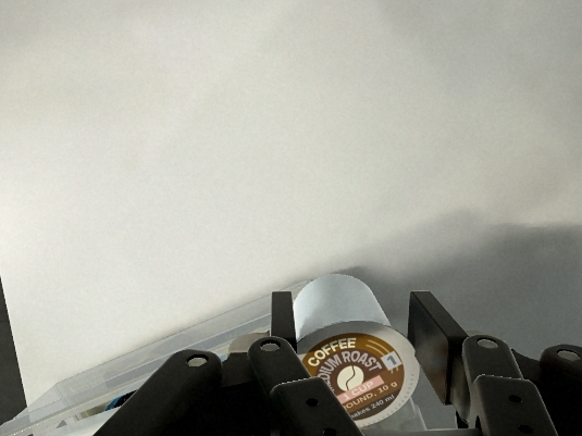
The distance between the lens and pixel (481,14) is 36.3 cm.
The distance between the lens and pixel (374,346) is 15.8 cm.
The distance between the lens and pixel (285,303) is 15.0 cm.
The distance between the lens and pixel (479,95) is 38.0 cm.
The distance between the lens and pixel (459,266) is 42.2 cm.
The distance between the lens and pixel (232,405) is 11.0 cm.
